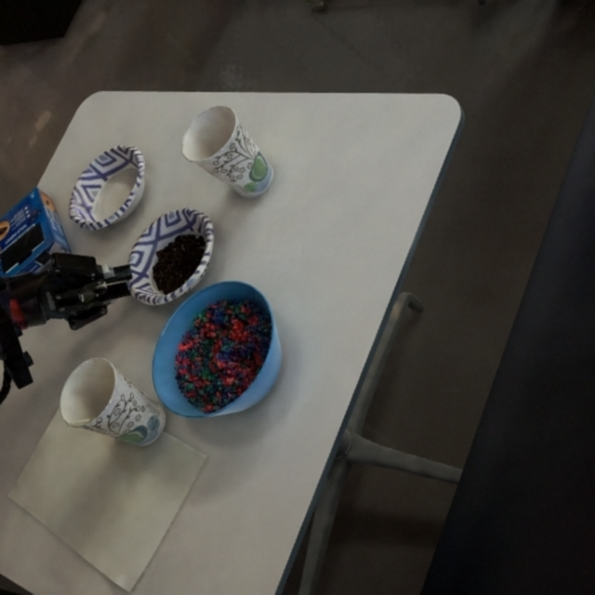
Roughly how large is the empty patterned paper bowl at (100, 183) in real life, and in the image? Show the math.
Physical size ≈ 14.8 cm
Opposite edges: (75, 224), (143, 156)
Apparent size = √((143 - 75)² + (224 - 156)²) = 96 px
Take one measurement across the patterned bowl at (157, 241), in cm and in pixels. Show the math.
Physical size ≈ 15.0 cm
Opposite edges: (132, 295), (209, 218)
Apparent size = √((209 - 132)² + (295 - 218)²) = 109 px
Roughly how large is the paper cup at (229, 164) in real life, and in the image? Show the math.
Physical size ≈ 13.2 cm
Opposite edges: (197, 116), (251, 197)
Apparent size = √((251 - 197)² + (197 - 116)²) = 97 px
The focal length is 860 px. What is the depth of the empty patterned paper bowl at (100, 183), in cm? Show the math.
Depth = focal length · physical size / apparent size = 860 · 14.8 / 96 = 132.6 cm
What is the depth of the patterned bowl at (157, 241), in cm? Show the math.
Depth = focal length · physical size / apparent size = 860 · 15.0 / 109 = 118.3 cm
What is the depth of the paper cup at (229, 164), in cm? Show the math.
Depth = focal length · physical size / apparent size = 860 · 13.2 / 97 = 117.0 cm
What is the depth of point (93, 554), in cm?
105.5
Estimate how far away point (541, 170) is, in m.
1.880
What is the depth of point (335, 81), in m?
2.365
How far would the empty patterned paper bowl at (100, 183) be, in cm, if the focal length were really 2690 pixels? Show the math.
Depth = focal length · physical size / apparent size = 2690 · 14.8 / 96 = 414.7 cm
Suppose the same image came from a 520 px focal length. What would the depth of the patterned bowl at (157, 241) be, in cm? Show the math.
Depth = focal length · physical size / apparent size = 520 · 15.0 / 109 = 71.6 cm
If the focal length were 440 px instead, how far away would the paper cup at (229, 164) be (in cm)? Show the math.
Depth = focal length · physical size / apparent size = 440 · 13.2 / 97 = 59.9 cm
